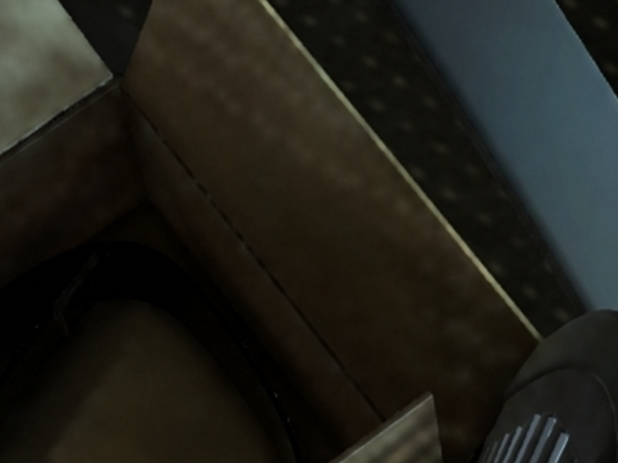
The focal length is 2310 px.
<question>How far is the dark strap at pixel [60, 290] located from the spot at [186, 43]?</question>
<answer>Approx. 176 millimetres.</answer>
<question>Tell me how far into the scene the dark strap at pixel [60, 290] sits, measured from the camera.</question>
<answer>Approx. 1025 millimetres.</answer>
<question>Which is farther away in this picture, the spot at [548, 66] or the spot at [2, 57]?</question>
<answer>The spot at [2, 57].</answer>
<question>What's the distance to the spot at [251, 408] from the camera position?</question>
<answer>Approx. 1018 millimetres.</answer>
